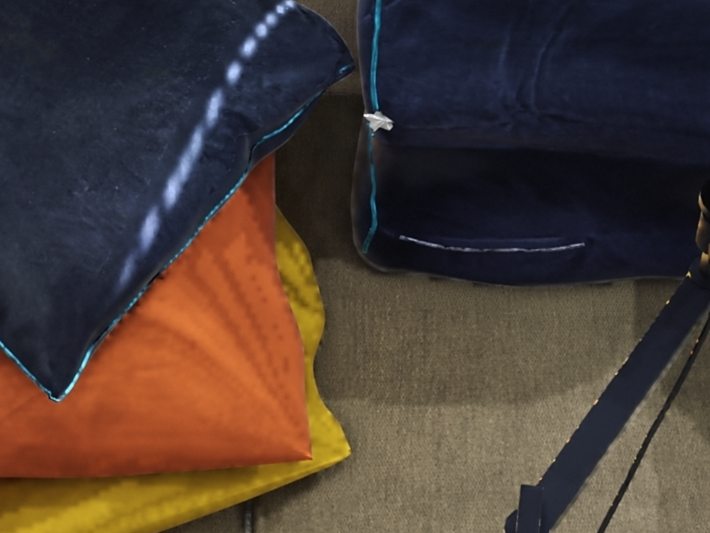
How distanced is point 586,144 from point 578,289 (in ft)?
0.60

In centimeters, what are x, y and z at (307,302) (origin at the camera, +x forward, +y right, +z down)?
(196.1, -4.3, 3.3)

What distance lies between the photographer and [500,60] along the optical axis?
183.9 centimetres

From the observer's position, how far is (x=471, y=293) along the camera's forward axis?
2034 mm

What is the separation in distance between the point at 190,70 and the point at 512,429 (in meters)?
0.45

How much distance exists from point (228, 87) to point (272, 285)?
19.3cm

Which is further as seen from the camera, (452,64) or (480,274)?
(480,274)

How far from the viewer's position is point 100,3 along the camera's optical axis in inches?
70.83

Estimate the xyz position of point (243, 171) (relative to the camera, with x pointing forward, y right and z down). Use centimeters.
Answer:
(182.5, -9.6, -8.2)

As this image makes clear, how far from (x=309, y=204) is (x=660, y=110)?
40.5cm

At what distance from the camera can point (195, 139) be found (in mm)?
1776

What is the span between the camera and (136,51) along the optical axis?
1.78 meters

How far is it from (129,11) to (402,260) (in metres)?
0.39

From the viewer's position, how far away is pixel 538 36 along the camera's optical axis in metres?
1.85

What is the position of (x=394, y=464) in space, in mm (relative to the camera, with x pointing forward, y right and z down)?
(1935, 36, 180)

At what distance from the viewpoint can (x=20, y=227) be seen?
1.71m

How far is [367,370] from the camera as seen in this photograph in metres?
1.99

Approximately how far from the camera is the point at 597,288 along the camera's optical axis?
6.662ft

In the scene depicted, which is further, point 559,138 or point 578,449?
point 559,138

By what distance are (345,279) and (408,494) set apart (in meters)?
0.24

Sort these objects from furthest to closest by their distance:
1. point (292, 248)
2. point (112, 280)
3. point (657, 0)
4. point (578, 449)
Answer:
point (292, 248), point (657, 0), point (112, 280), point (578, 449)

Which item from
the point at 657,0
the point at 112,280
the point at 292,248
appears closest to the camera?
the point at 112,280

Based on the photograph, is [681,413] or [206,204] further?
[681,413]
